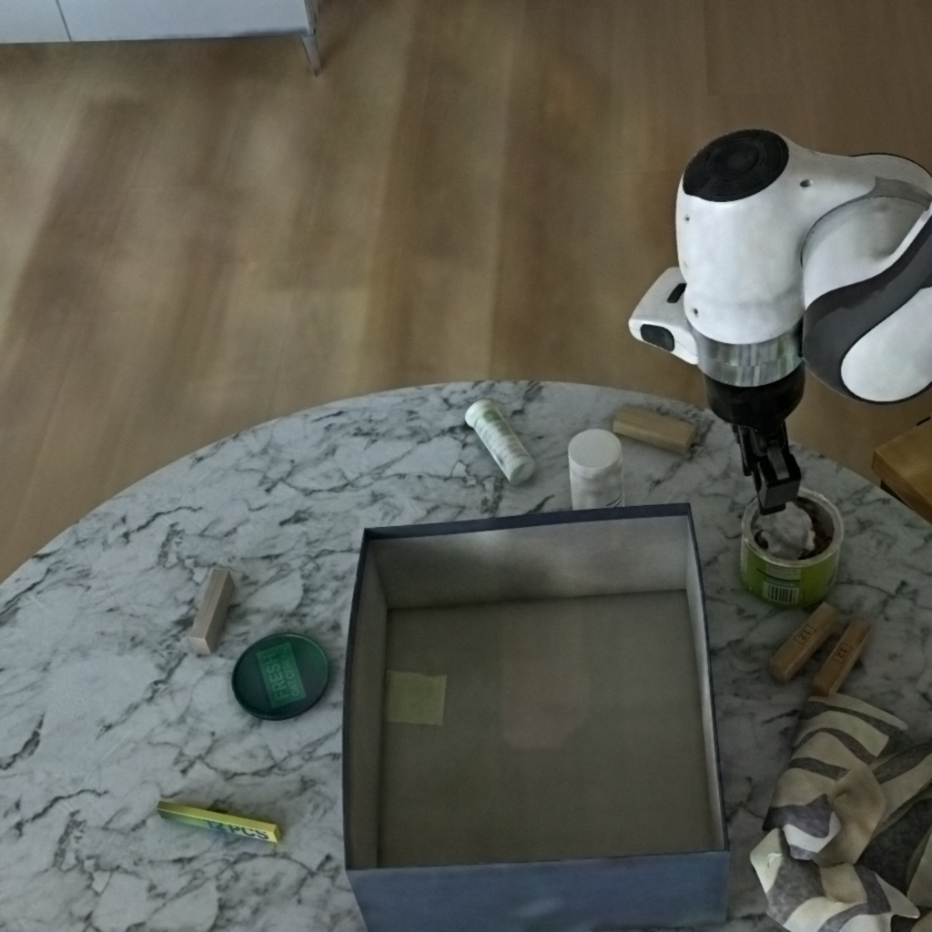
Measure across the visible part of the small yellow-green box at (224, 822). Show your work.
Physical size ≈ 10.4 cm
Edge pixels: (156, 808), (280, 834)
Size in pixels = √((280 − 156)² + (834 − 808)²) = 127 px
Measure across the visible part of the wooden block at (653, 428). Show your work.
Physical size ≈ 7.6 cm
Edge pixels: (615, 416), (692, 441)
Size in pixels = √((692 − 615)² + (441 − 416)²) = 81 px
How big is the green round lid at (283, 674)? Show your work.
Physical size ≈ 8.5 cm
Edge pixels: (235, 699), (326, 653)
Size in pixels = √((326 − 235)² + (699 − 653)²) = 102 px
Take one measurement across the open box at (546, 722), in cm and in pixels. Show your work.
Physical size ≈ 29.9 cm
Edge pixels: (342, 735), (715, 713)
Size in pixels = √((715 − 342)² + (735 − 713)²) = 374 px
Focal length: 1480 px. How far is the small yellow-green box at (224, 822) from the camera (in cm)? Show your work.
Distance from the camera = focal length × physical size / size in pixels = 1480 × 10.4 / 127 = 121.2 cm
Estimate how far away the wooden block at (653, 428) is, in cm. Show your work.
Distance from the camera = focal length × physical size / size in pixels = 1480 × 7.6 / 81 = 138.9 cm
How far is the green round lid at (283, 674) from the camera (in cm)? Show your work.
Distance from the camera = focal length × physical size / size in pixels = 1480 × 8.5 / 102 = 123.3 cm
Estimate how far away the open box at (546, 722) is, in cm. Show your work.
Distance from the camera = focal length × physical size / size in pixels = 1480 × 29.9 / 374 = 118.3 cm
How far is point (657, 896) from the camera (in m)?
1.048
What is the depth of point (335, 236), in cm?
278.7
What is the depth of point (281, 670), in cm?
126.7
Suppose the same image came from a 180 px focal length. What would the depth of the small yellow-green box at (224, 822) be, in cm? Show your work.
Distance from the camera = focal length × physical size / size in pixels = 180 × 10.4 / 127 = 14.7 cm
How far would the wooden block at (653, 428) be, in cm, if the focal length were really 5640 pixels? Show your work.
Distance from the camera = focal length × physical size / size in pixels = 5640 × 7.6 / 81 = 529.2 cm
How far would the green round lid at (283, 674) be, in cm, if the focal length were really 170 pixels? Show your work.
Distance from the camera = focal length × physical size / size in pixels = 170 × 8.5 / 102 = 14.2 cm
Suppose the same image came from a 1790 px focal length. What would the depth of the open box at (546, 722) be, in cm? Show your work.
Distance from the camera = focal length × physical size / size in pixels = 1790 × 29.9 / 374 = 143.1 cm
